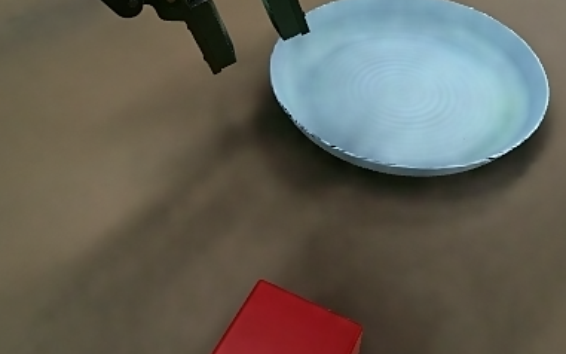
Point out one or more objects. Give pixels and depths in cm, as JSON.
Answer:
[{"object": "blue plate", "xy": [436, 79], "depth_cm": 42.3}]

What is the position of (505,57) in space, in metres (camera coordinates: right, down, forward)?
(0.163, -0.087, 0.427)

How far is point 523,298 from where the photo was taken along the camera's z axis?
0.31 metres

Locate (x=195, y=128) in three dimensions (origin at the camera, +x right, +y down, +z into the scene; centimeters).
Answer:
(-5.9, -3.3, 39.7)

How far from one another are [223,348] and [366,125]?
0.20m

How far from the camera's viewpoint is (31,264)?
0.33 meters

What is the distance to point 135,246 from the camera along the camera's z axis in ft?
1.10

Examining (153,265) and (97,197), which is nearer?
(153,265)

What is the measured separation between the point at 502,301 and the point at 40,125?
1.011ft

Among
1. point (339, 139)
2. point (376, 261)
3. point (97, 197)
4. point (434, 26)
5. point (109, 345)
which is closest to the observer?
point (109, 345)

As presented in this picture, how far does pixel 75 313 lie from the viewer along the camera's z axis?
0.31m

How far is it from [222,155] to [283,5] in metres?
0.11

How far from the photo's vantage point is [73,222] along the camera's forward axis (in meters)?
0.35

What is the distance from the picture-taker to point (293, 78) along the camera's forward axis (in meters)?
0.42

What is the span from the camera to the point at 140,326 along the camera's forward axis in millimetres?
304

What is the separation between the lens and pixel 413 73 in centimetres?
42.8

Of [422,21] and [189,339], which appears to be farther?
[422,21]

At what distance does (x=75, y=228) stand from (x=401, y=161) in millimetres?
200
